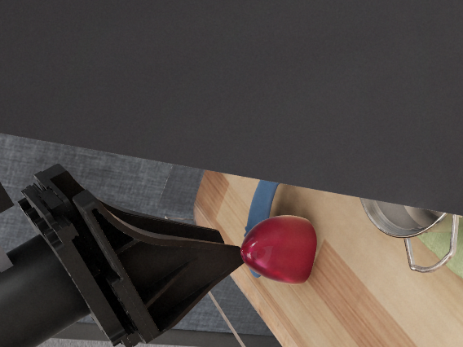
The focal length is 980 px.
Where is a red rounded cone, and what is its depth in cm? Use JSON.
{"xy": [291, 243], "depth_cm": 60.6}
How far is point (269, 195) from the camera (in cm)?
64.1
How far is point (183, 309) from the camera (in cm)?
61.4
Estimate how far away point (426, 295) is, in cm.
52.7
